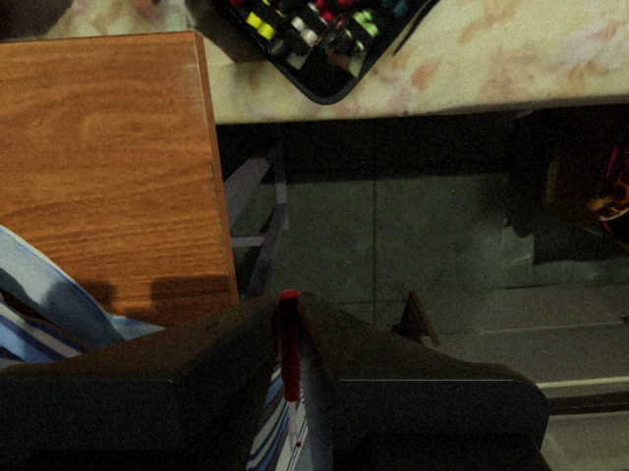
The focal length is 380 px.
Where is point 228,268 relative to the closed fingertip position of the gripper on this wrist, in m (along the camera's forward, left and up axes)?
(0.099, 0.043, 0.003)

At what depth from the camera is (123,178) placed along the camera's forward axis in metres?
0.205

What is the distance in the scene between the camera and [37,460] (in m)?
0.054

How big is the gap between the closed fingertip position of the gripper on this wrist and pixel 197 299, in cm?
12.4

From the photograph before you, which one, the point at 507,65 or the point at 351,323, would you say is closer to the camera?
the point at 351,323

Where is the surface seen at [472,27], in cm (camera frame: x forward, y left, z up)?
(34.0, -14.0, 18.5)

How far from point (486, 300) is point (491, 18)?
2.874ft

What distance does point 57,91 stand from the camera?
0.190m

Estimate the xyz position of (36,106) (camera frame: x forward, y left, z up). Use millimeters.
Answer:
(192, 139, 65)

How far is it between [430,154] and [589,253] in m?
0.553

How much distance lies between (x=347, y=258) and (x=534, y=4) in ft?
2.653

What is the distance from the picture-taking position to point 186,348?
61mm

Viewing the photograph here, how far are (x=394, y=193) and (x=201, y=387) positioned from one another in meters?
1.003

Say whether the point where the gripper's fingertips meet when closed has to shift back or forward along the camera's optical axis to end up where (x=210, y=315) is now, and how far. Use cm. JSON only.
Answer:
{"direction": "back", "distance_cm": 3.9}

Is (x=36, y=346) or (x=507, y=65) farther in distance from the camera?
(x=507, y=65)

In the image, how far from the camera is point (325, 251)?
3.550 feet

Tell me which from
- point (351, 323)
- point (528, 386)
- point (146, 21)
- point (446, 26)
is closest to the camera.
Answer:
point (528, 386)

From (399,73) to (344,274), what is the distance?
793mm

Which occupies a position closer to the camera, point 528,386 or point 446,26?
point 528,386

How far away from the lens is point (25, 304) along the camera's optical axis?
9.09 inches

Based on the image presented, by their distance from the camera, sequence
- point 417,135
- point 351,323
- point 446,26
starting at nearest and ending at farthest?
point 351,323 < point 446,26 < point 417,135

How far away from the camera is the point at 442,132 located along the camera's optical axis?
0.971m

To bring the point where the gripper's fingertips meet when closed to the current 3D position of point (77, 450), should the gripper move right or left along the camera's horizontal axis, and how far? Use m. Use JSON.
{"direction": "left", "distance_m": 0.026}

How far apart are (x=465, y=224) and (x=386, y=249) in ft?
0.738

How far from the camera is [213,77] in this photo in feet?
1.249

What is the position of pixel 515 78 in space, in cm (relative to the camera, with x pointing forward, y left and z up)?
(35.7, -18.8, 14.7)

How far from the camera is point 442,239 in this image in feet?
3.511
